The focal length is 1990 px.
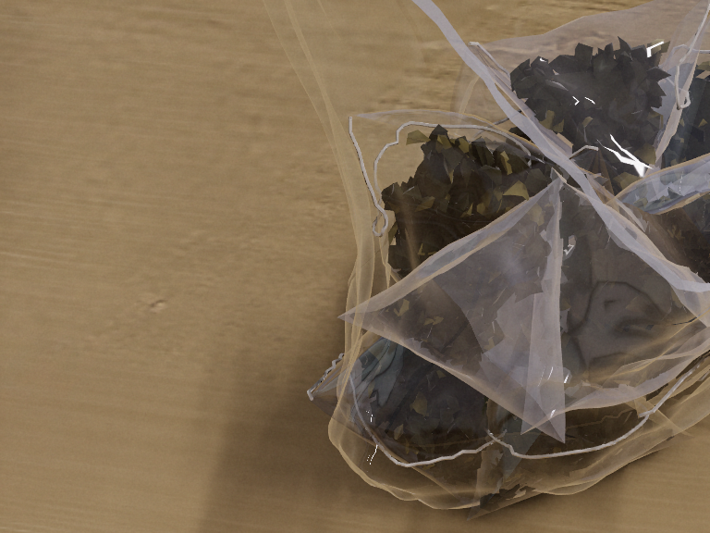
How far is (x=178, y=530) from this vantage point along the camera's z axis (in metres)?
0.441

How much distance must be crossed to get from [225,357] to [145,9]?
103 millimetres

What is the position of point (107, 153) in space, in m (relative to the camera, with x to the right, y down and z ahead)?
(-0.061, -0.028, 0.491)

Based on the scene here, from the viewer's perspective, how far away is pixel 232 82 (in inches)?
19.60

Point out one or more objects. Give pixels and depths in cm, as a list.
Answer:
- translucent bag (613,463): 42.3 cm

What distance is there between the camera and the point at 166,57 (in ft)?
1.651

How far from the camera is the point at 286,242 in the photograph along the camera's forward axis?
1.556 feet

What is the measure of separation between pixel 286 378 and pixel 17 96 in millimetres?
107

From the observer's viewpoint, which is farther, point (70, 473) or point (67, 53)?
point (67, 53)

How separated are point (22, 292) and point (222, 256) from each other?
48 mm

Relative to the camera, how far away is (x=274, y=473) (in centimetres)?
44.6

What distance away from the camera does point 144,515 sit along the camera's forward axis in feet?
1.454

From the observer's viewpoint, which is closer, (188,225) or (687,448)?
(687,448)

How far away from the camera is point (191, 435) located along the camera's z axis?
0.452m

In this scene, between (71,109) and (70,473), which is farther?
(71,109)

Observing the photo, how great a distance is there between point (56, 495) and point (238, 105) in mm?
110

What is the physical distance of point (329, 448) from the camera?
447 mm

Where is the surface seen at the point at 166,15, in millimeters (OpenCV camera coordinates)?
(-48, -64, 510)
